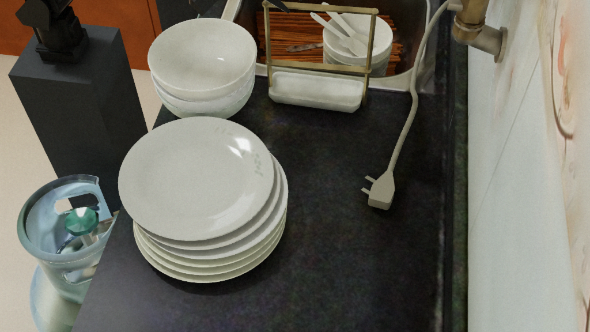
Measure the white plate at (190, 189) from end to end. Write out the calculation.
Physical size ≈ 19.9 cm
Endpoints: (118, 178), (274, 178)
Apparent size = 274 − 118 = 156 px
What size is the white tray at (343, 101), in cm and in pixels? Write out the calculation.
Physical size ≈ 14.0 cm
Endpoints: (271, 86), (362, 97)
Apparent size = √((362 − 271)² + (97 − 86)²) = 92 px
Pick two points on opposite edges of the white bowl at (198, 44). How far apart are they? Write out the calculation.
Physical size ≈ 15.4 cm
Endpoints: (147, 59), (255, 59)
Apparent size = 255 − 147 = 108 px
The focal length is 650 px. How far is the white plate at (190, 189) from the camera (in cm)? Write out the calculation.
Distance = focal length × physical size / apparent size = 650 × 19.9 / 156 = 82.9 cm
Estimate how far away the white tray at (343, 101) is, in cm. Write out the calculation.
Distance = focal length × physical size / apparent size = 650 × 14.0 / 92 = 98.9 cm
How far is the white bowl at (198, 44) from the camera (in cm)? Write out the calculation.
Distance = focal length × physical size / apparent size = 650 × 15.4 / 108 = 92.7 cm
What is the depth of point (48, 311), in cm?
115.1
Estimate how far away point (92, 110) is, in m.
1.080
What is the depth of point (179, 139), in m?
0.879
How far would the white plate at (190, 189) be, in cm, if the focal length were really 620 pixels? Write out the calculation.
Distance = focal length × physical size / apparent size = 620 × 19.9 / 156 = 79.1 cm
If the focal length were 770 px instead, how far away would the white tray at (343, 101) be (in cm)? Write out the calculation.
Distance = focal length × physical size / apparent size = 770 × 14.0 / 92 = 117.2 cm
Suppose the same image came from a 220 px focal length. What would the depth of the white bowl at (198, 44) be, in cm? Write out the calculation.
Distance = focal length × physical size / apparent size = 220 × 15.4 / 108 = 31.4 cm
